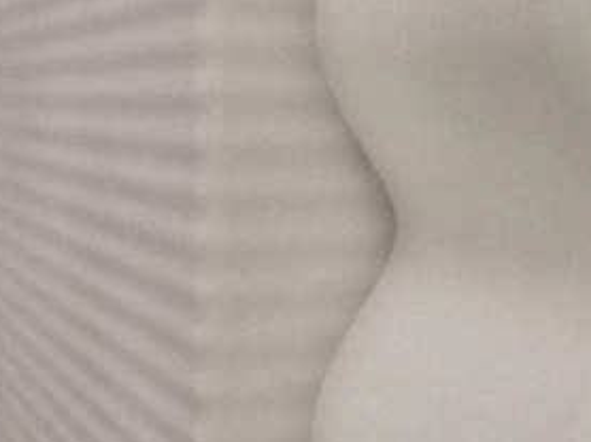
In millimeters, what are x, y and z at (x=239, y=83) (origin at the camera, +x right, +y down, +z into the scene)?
(-7, -16, 133)

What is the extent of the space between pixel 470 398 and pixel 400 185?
0.033 m

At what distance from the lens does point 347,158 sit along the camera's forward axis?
140 millimetres

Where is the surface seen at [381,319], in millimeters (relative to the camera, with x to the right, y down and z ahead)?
(11, 12, 138)

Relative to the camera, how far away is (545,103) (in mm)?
101

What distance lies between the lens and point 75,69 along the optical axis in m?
0.186

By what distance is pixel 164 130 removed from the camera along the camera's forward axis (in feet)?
0.472

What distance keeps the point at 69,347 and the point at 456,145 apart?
98 mm

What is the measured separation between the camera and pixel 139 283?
0.515 feet

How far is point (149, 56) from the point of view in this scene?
14.9cm

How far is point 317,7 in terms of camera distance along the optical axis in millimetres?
135

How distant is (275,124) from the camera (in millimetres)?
135

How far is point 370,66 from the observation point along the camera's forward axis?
126 mm

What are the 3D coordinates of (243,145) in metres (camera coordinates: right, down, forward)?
(-0.006, -0.009, 0.134)
